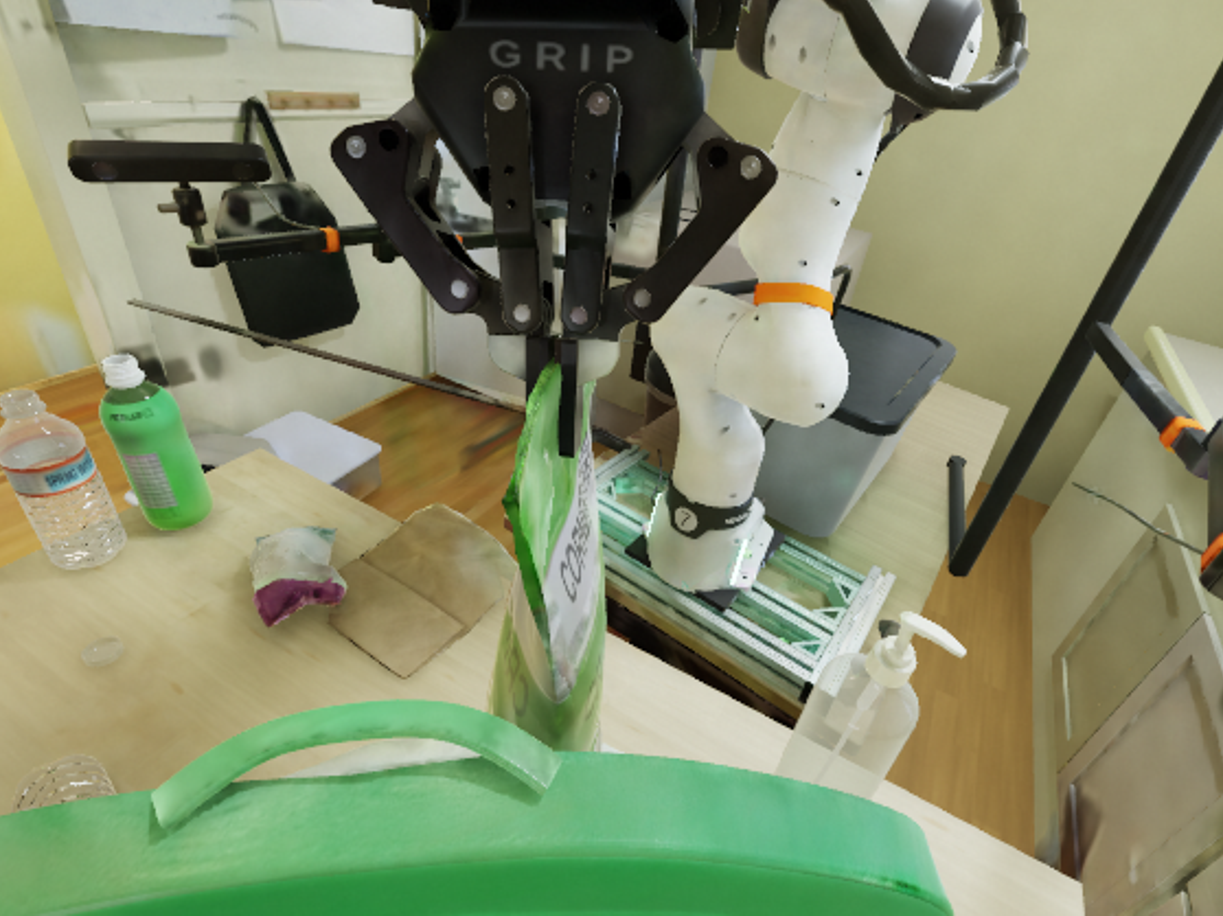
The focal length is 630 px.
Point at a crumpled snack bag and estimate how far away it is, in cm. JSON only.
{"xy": [279, 562], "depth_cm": 63.8}
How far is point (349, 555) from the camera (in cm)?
73.8
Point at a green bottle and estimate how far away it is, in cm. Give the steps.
Location: (167, 505)
Edge pixels: (113, 355), (190, 526)
Span in the image = √((190 - 113)² + (526 - 355)²) = 188 px
True span ≈ 20.3 cm
Depth = focal length × true span / span in the image = 630 × 20.3 / 188 = 68.0 cm
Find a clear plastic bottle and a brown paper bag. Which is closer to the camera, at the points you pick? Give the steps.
Clear plastic bottle: pixel (62, 498), depth ≈ 61.6 cm
Brown paper bag: pixel (439, 564), depth ≈ 73.0 cm
Depths: 61.6 < 73.0
Closer: clear plastic bottle
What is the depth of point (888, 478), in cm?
127.7
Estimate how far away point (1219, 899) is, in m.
0.872
